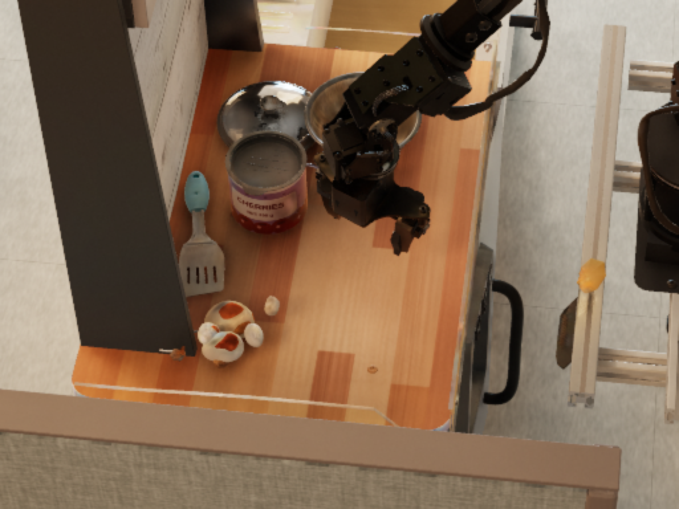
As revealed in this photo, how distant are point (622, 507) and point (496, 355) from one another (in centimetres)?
22.5

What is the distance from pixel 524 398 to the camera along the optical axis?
7.513ft

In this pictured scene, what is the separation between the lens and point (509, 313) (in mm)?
2362

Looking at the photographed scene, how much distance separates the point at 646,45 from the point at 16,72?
0.753 meters

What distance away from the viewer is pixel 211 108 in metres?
1.844

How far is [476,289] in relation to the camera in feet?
6.058

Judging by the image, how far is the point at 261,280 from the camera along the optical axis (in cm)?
172.3

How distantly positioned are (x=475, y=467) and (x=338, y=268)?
384mm

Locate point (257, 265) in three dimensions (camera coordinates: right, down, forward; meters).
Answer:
(-0.065, 0.009, 1.733)

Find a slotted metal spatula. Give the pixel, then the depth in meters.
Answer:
[199, 253], 1.722 meters

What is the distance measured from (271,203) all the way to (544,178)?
815 mm

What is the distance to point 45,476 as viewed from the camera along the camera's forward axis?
4.728 feet

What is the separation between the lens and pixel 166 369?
1.669 metres

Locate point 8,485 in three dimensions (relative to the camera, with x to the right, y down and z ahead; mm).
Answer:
(-220, 154, 1458)

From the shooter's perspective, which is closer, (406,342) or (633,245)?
(406,342)

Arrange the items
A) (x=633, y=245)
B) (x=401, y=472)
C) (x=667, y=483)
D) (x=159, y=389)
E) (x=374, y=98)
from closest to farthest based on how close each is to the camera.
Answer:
1. (x=401, y=472)
2. (x=374, y=98)
3. (x=159, y=389)
4. (x=667, y=483)
5. (x=633, y=245)

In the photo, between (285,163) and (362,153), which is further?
(285,163)

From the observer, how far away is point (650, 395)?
228.9 cm

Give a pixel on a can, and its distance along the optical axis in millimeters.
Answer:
(283, 206), 1730 millimeters
